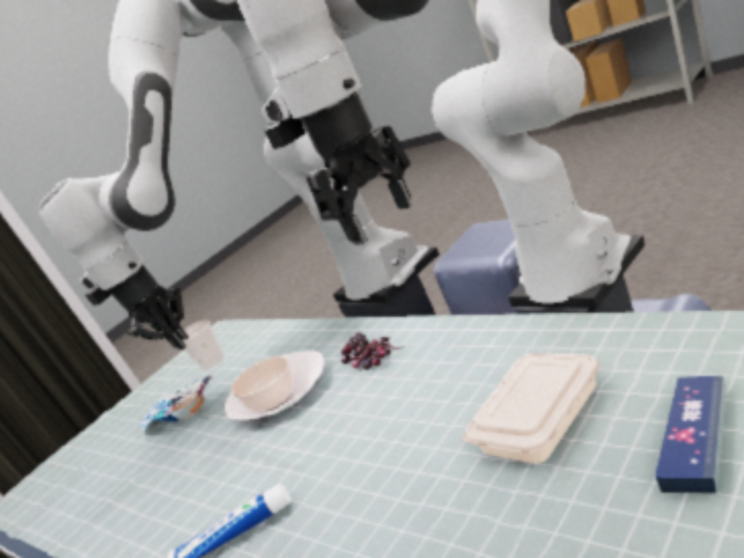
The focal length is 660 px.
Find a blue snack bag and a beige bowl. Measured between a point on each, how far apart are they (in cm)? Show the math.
Blue snack bag: pixel (172, 413), depth ≈ 128.7 cm
Beige bowl: pixel (260, 381), depth ≈ 126.2 cm
Difference in the image plane ≈ 18.9 cm
Depth difference = 128.7 - 126.2 = 2.5 cm
Distance = sqrt(difference in the image plane^2 + depth difference^2) = sqrt(18.9^2 + 2.5^2) = 19.1 cm
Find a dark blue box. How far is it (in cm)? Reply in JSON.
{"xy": [704, 407], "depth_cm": 75.5}
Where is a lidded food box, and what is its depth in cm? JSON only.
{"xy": [544, 452], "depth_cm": 81.1}
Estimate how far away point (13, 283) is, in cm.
193.4
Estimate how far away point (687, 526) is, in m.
0.663
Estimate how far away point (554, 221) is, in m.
1.053
